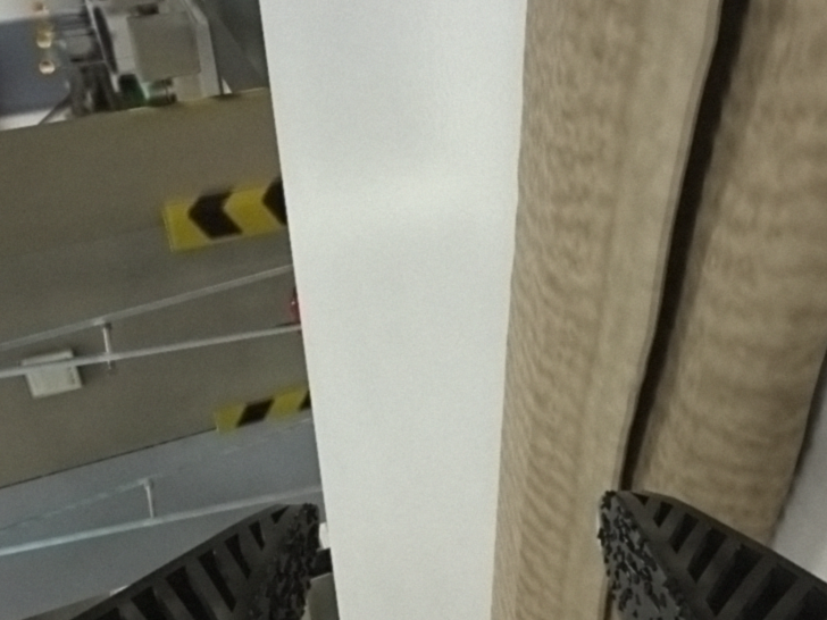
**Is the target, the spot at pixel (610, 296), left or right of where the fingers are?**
right

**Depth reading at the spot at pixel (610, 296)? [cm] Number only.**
16.4

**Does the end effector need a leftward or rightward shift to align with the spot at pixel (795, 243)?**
right

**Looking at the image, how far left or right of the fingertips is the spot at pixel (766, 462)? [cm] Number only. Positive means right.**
5.3

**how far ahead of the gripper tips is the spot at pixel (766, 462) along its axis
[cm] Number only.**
3.8

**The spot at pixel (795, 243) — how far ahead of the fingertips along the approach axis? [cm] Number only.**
3.9

